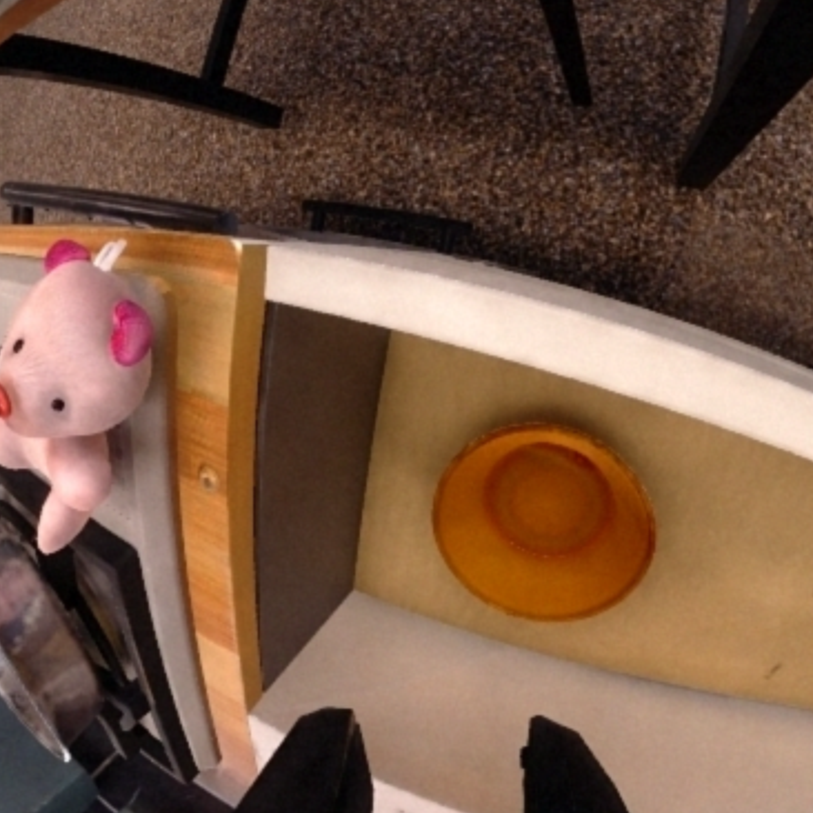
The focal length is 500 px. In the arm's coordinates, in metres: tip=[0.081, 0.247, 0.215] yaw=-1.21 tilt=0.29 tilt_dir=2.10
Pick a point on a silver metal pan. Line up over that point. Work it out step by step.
Silver metal pan: at (27, 676)
Going straight down, the gripper lands at: (548, 493)
Offset right in the image ≈ -0.122 m
Offset up in the image ≈ -0.015 m
Image right, in the arm's axes = (cos(yaw), sin(yaw)) = (cos(-1.21), sin(-1.21)) = (0.353, -0.936)
Image up, in the arm's axes = (-sin(yaw), cos(yaw)) = (0.936, 0.353)
Move = offset right × image right + offset up × image up = -0.122 × (0.353, -0.936) + (-0.015) × (0.936, 0.353) = (-0.057, 0.109) m
Target = tip + move = (0.081, 0.247) + (-0.057, 0.109) = (0.024, 0.356) m
Distance to move = √((-0.057)² + 0.109²) = 0.123 m
Lined up before the move (within 0.02 m)? 0.123 ≥ 0.02, so no
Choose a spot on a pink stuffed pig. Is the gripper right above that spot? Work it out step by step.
Pink stuffed pig: at (94, 349)
Going straight down, the gripper lands at: (548, 493)
Offset right in the image ≈ -0.070 m
Offset up in the image ≈ 0.072 m
Image right, in the arm's axes = (cos(yaw), sin(yaw)) = (cos(-1.21), sin(-1.21)) = (0.353, -0.936)
Image up, in the arm's axes = (-sin(yaw), cos(yaw)) = (0.936, 0.353)
Move = offset right × image right + offset up × image up = -0.070 × (0.353, -0.936) + 0.072 × (0.936, 0.353) = (0.043, 0.091) m
Target = tip + move = (0.081, 0.247) + (0.043, 0.091) = (0.124, 0.338) m
Distance to move = √(0.043² + 0.091²) = 0.101 m
Lined up (within 0.02 m)? 0.101 ≥ 0.02, so no
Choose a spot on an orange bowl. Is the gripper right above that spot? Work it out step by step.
Orange bowl: at (536, 540)
Going straight down, the gripper lands at: (548, 493)
Offset right in the image ≈ -0.003 m
Offset up in the image ≈ -0.022 m
Image right, in the arm's axes = (cos(yaw), sin(yaw)) = (cos(-1.21), sin(-1.21)) = (0.353, -0.936)
Image up, in the arm's axes = (-sin(yaw), cos(yaw)) = (0.936, 0.353)
Move = offset right × image right + offset up × image up = -0.003 × (0.353, -0.936) + (-0.022) × (0.936, 0.353) = (-0.022, -0.005) m
Target = tip + move = (0.081, 0.247) + (-0.022, -0.005) = (0.059, 0.242) m
Distance to move = √((-0.022)² + (-0.005)²) = 0.023 m
Lined up (within 0.02 m)? 0.023 ≥ 0.02, so no
